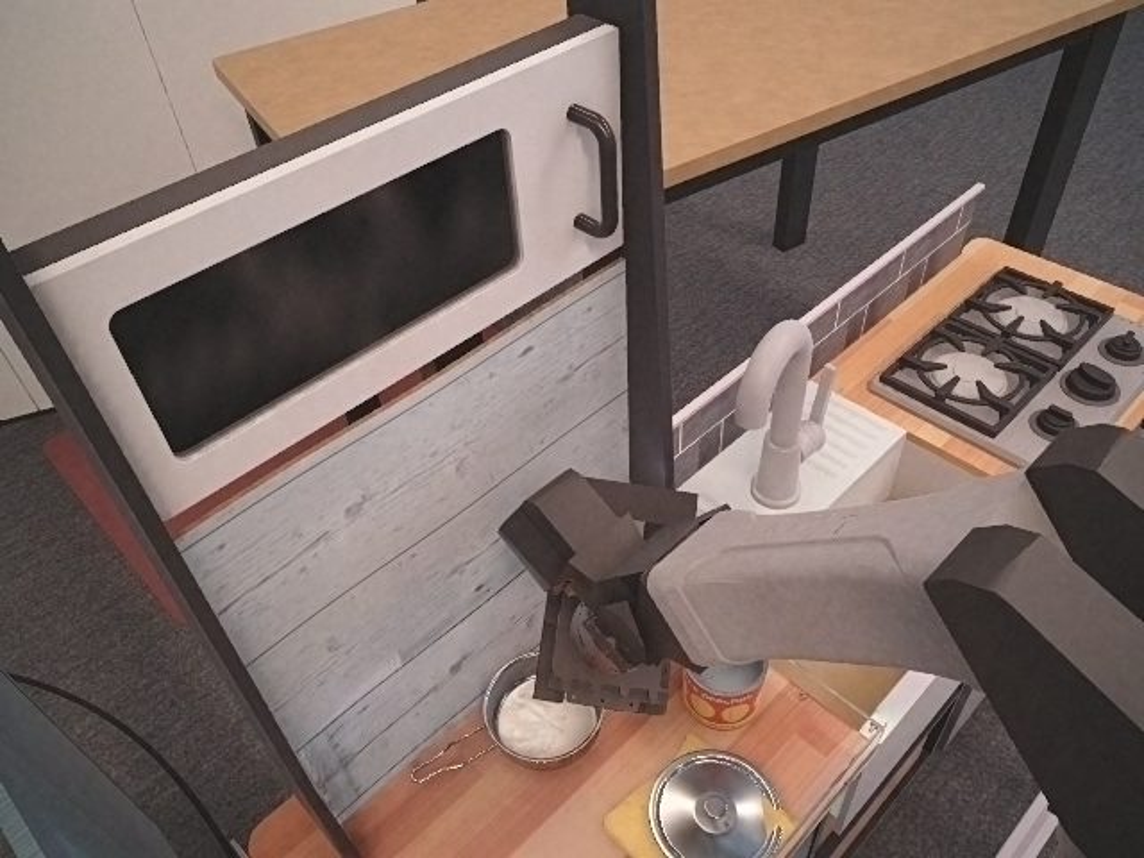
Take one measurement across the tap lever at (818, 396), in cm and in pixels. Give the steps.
Real size ≈ 7.0 cm
Endpoints: (811, 441), (823, 370)
Size in the image = √((823 − 811)² + (441 − 370)²) = 72 px
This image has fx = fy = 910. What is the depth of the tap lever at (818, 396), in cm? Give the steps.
Distance = focal length × real size / size in the image = 910 × 7.0 / 72 = 88.5 cm
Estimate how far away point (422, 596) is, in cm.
60.9
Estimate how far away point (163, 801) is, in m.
1.241
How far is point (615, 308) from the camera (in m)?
0.610
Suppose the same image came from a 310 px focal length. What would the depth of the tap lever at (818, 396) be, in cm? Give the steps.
Distance = focal length × real size / size in the image = 310 × 7.0 / 72 = 30.1 cm
